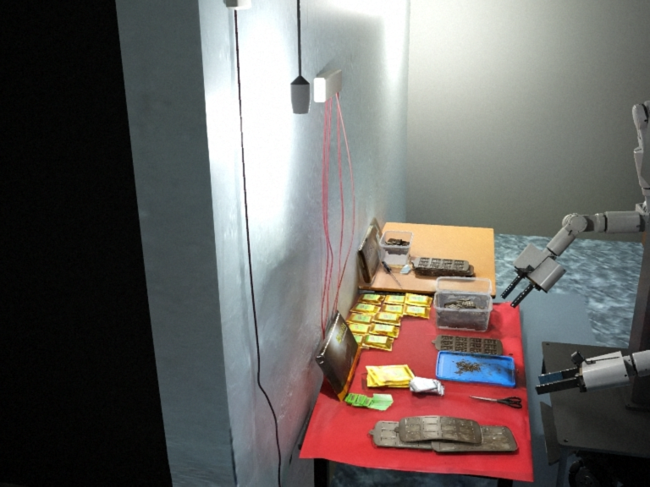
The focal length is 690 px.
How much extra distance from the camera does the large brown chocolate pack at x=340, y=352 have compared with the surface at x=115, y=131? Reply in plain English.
From the viewpoint, the large brown chocolate pack at x=340, y=352 is farther than the surface at x=115, y=131 by approximately 0.39 m.
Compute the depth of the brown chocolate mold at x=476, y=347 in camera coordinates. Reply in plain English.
In this image, the depth of the brown chocolate mold at x=476, y=347 is roughly 2.19 m.
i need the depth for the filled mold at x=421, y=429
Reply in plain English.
The filled mold at x=421, y=429 has a depth from the camera of 1.76 m.
